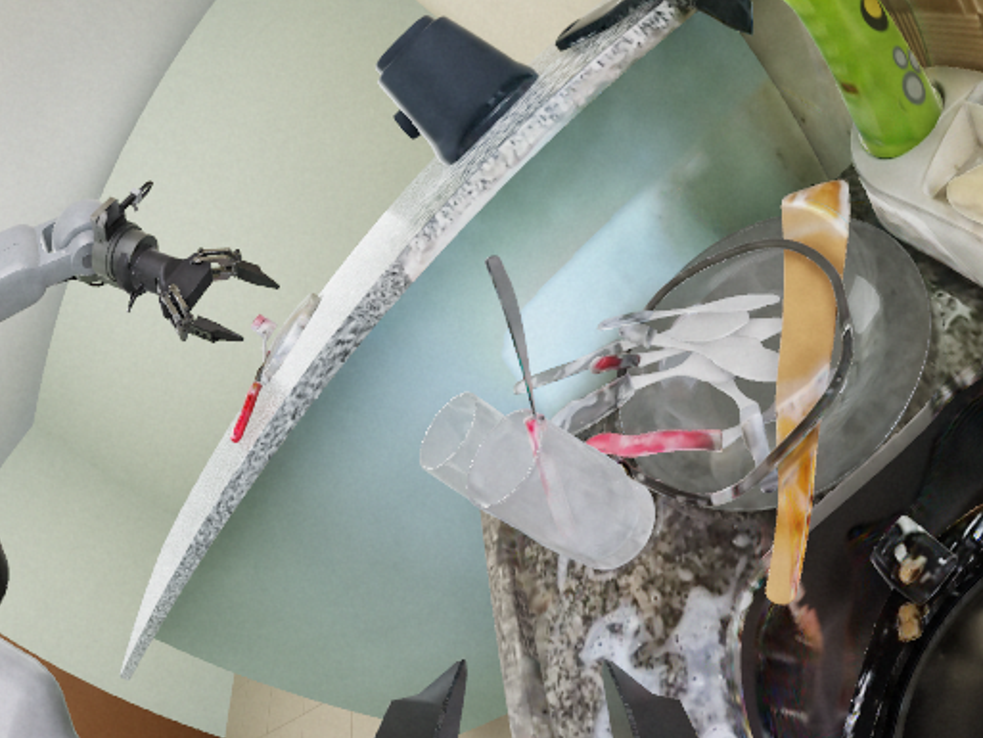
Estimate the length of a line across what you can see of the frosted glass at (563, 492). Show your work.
Physical size ≈ 12.7 cm
Opposite edges: (480, 444), (647, 541)
Apparent size = √((647 - 480)² + (541 - 444)²) = 193 px
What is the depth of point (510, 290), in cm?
25.6
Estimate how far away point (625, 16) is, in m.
0.37
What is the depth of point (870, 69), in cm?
21.1
